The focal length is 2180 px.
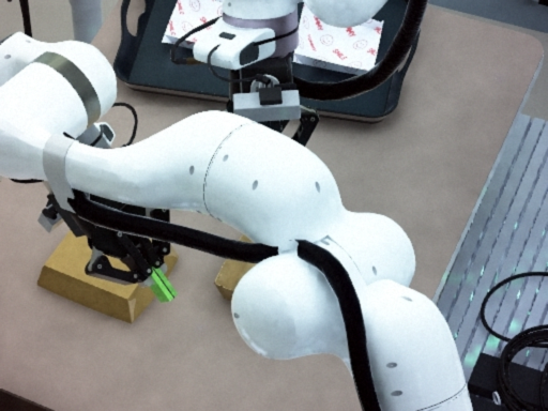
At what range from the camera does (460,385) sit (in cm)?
220.0

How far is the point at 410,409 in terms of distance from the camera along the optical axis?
2.175 meters

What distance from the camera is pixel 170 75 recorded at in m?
3.041

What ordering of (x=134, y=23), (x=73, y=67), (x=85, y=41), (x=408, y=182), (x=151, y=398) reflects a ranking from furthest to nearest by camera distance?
(x=85, y=41) → (x=134, y=23) → (x=408, y=182) → (x=151, y=398) → (x=73, y=67)

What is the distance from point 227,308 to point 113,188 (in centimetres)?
51.3

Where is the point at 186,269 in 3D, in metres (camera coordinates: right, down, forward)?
(-0.113, 0.082, 2.814)

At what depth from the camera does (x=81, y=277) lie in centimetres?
275.7

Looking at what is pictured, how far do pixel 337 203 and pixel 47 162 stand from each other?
319 millimetres

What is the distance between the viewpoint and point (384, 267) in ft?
7.369

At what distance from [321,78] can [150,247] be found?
0.580 meters

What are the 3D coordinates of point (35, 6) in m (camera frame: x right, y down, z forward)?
(-0.486, -0.405, 4.449)

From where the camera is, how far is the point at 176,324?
2.753 metres

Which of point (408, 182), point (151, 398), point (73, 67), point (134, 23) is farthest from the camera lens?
point (134, 23)

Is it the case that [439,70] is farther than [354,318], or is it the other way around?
[439,70]

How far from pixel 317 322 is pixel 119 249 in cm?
42.4

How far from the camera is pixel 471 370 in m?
2.869

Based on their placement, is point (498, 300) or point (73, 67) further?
point (498, 300)

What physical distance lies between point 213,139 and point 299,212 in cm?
12.4

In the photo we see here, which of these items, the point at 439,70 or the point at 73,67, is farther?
the point at 439,70

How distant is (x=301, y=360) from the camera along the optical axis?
2.717 m

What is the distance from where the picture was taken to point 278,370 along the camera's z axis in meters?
2.705

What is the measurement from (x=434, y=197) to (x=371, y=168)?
96mm

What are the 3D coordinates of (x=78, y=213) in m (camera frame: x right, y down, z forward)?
(-0.210, 0.009, 2.343)
